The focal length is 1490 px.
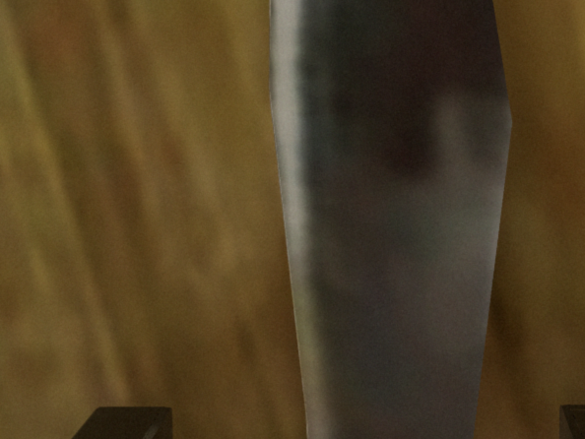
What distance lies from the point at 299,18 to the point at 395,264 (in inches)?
1.14

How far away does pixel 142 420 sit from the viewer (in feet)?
0.497

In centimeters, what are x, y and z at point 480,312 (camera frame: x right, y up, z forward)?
(2.1, -1.0, 16.5)

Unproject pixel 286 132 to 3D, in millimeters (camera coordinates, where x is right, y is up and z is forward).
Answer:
(-1, 10, 164)

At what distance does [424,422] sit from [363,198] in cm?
2.6

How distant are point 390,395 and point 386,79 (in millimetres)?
35

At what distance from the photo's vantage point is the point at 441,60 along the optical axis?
0.162 m

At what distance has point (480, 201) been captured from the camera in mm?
164

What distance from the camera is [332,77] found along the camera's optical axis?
163 mm

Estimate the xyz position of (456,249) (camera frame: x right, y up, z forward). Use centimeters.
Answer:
(1.8, -0.3, 16.5)

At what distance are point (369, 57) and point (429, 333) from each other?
31mm

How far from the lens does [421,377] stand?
6.56 inches

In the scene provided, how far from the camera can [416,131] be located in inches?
6.43

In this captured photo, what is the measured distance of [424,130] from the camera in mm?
163

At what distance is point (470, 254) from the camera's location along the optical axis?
16.4cm

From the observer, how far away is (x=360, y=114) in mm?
163

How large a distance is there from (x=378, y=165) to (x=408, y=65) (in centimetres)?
1.1
